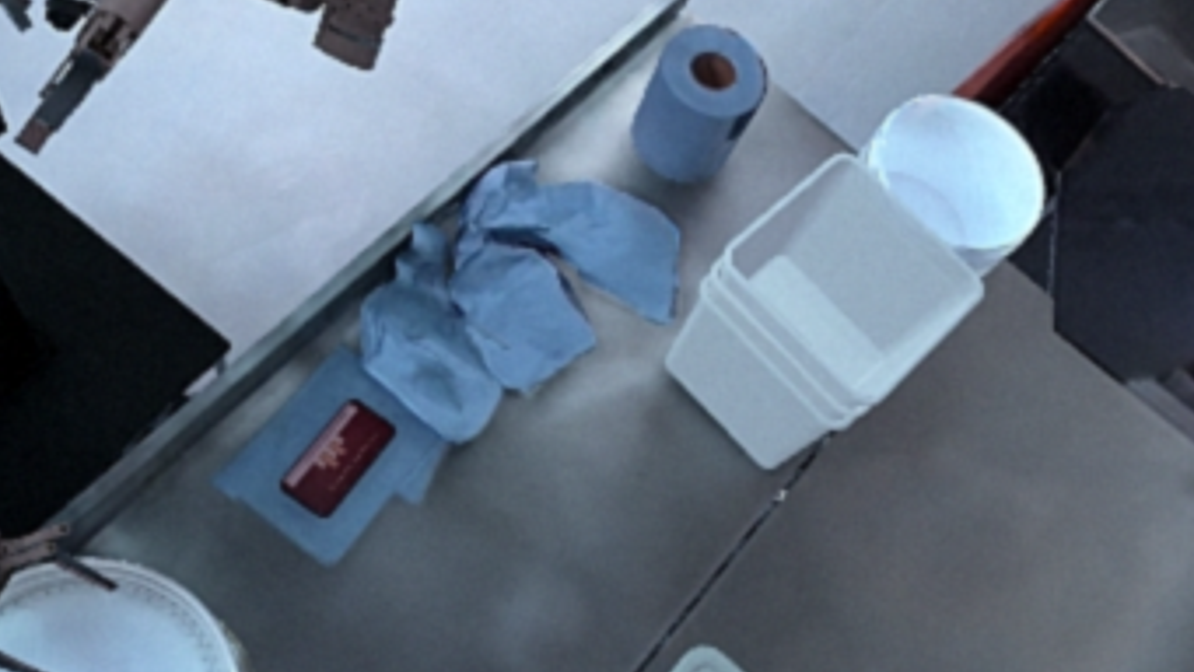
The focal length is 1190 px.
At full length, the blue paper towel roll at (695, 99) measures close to 0.22 meters.
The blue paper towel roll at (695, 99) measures 0.14 meters across.
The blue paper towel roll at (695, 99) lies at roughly 1.56 meters from the camera.
